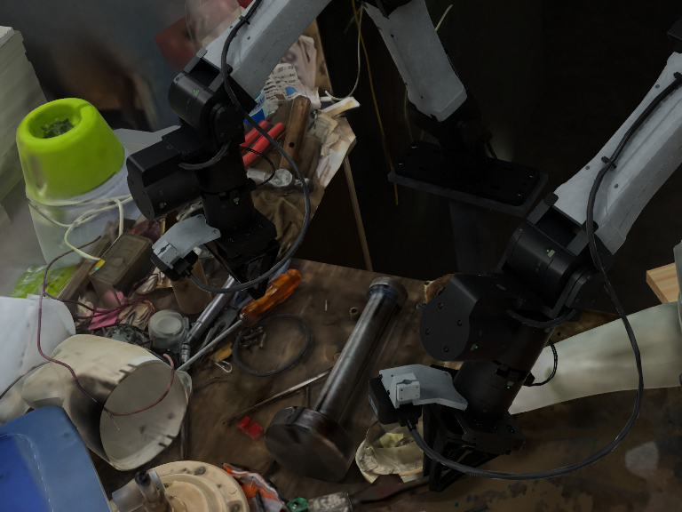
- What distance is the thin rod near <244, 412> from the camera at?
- 4.0 ft
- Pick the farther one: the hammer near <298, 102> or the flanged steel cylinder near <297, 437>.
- the hammer
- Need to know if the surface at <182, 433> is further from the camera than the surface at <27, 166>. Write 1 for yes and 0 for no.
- 0
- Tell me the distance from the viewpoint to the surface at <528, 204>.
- 4.5 ft
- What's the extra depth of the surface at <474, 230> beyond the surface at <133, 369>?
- 1.2 ft
